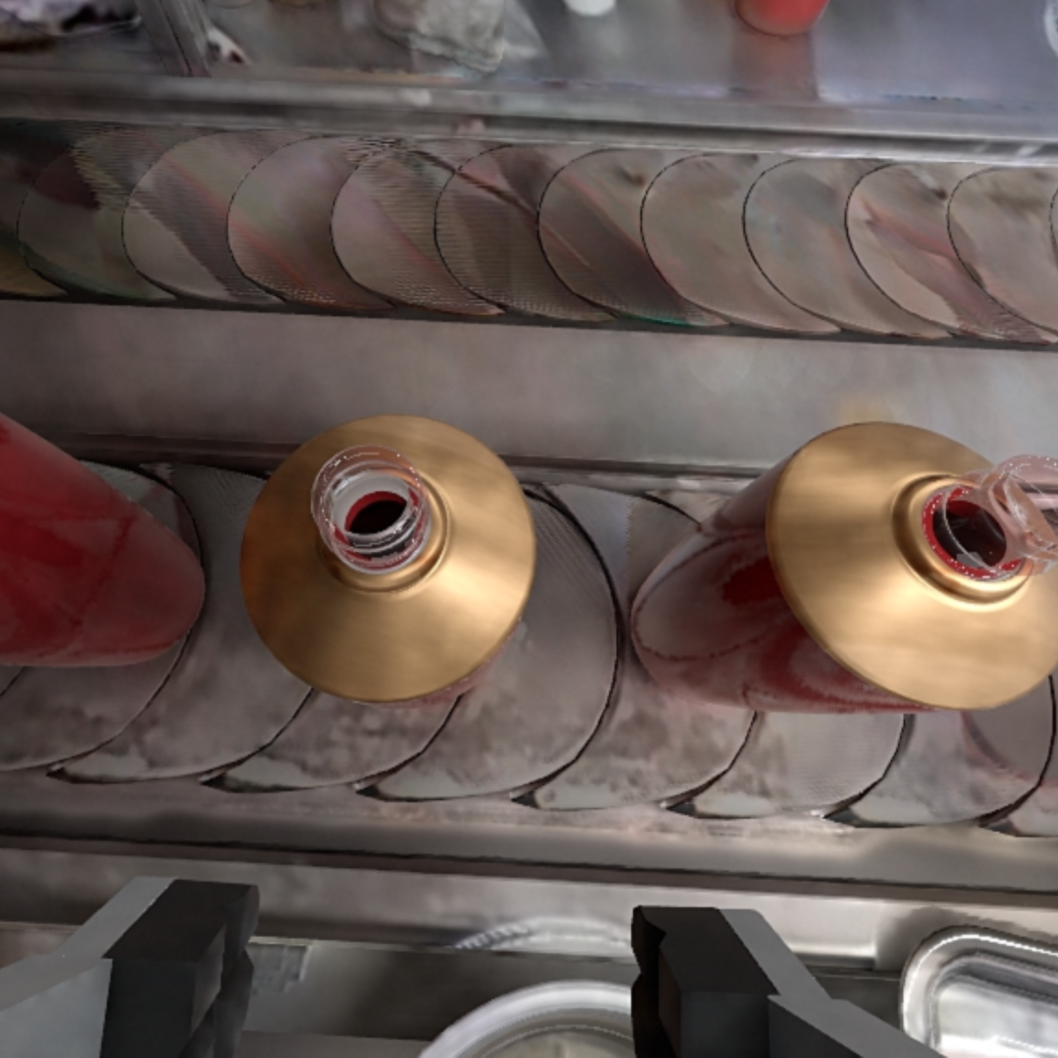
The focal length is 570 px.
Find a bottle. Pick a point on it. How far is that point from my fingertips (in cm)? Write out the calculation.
Where the fingertips would meet: at (443, 949), depth ≈ 7.2 cm
Bottle: at (376, 517), depth ≈ 20.6 cm
Forward = object depth − fingertip depth = 20.6 − 7.2 = 13.4 cm
Right of the fingertips ≈ -3.1 cm
Down from the fingertips ≈ -4.3 cm
Straight-line distance = √(forward² + right² + down²) = √(13.4² + (-3.1)² + (-4.3)²) = 14.4 cm
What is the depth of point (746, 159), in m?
0.452
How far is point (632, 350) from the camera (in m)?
0.367
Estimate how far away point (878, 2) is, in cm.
56.5
